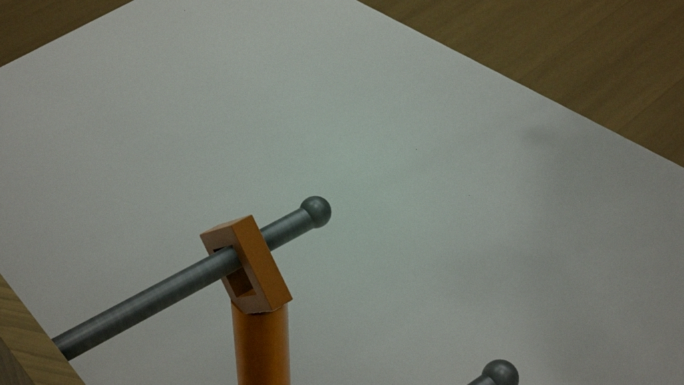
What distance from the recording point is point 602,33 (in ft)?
5.998

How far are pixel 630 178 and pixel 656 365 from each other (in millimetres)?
99

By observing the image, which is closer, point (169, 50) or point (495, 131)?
point (495, 131)

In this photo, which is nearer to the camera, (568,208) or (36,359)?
(36,359)

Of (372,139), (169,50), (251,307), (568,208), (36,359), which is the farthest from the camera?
(169,50)

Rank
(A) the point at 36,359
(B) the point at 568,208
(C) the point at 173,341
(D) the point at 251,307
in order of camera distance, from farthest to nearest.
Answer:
(B) the point at 568,208 > (C) the point at 173,341 > (D) the point at 251,307 > (A) the point at 36,359

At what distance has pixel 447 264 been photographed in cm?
42.7

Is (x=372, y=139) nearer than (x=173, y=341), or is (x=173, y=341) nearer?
(x=173, y=341)

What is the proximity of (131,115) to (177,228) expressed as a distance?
0.076 metres

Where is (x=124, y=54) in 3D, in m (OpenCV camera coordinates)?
(-0.103, -0.065, 0.527)

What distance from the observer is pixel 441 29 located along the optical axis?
1.835 m

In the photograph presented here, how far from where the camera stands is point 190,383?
15.14 inches

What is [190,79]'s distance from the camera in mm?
513

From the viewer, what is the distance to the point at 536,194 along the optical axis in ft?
1.499

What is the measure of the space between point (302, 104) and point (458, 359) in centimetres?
15.6

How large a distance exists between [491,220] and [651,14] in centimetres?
153.0

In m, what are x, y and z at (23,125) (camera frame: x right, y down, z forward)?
(-0.140, -0.029, 0.487)

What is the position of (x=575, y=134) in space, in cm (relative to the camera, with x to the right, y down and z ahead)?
(10.2, -2.5, 48.5)

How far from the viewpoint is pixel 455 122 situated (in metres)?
0.491

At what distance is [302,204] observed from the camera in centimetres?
26.8

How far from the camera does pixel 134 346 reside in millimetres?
397

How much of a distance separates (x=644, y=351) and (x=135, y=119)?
0.779 feet

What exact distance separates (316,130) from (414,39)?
0.083 m
